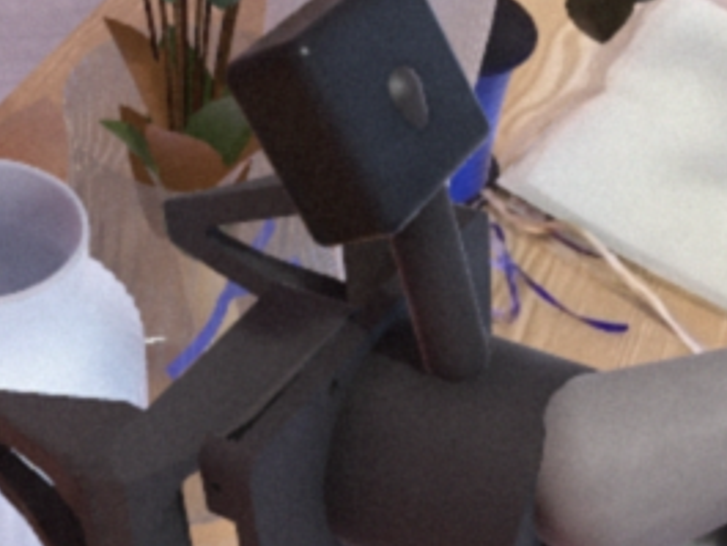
Question: Out of the loose ribbon scraps @ [514, 270] and the surface at [670, 26], which is closer in?
Answer: loose ribbon scraps @ [514, 270]

Question: How far is the surface at [149, 489] from me, looking through this camera, in cm?
Answer: 27.7

Question: How far does the camera sit from the surface at [506, 248], in cm?
Answer: 74.6

Question: Which is the more faraway one, the surface at [659, 207] or the surface at [330, 454]?
Answer: surface at [659, 207]

Question: Please tell me the depth of the surface at [434, 363] as seen from the camera. Answer in cm.
Answer: 29.5

Question: Estimate the distance from the camera to the surface at [637, 108]. Answer in cm.
Answer: 84.4

